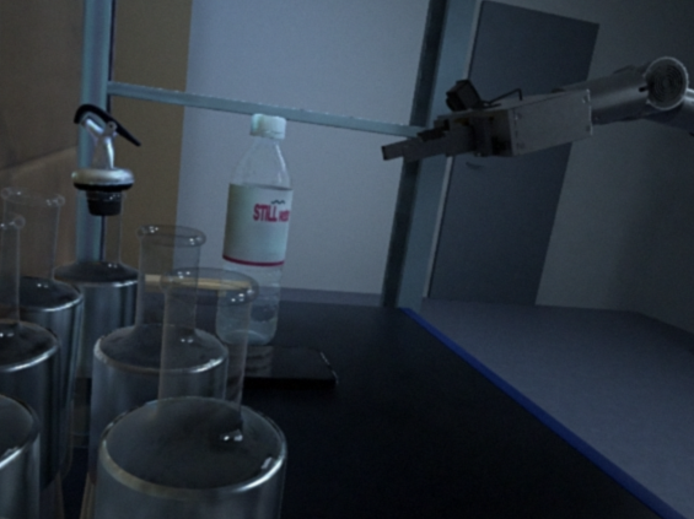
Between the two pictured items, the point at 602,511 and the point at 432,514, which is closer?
the point at 432,514

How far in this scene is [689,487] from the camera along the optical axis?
75.72 inches

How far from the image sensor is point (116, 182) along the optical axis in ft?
0.992

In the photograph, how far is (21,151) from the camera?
38.4 cm

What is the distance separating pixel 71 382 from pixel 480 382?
37.5 cm

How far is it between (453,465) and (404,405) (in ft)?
0.282

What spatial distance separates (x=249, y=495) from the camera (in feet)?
0.469

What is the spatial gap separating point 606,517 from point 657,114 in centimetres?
50.5

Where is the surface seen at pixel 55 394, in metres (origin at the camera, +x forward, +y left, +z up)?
(0.208, 0.117, -0.054)

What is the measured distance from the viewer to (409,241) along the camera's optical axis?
2.427ft

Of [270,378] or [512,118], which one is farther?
[512,118]

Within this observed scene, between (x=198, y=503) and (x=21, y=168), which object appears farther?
(x=21, y=168)

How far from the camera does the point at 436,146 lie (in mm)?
542

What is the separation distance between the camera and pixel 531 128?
51.9cm

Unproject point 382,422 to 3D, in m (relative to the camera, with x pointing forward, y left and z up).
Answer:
(0.413, -0.026, -0.124)

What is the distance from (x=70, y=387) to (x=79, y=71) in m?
0.436

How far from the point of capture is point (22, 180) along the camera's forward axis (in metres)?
0.393

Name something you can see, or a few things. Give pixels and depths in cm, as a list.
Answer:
- glass bottle (210, 496): 13.6 cm
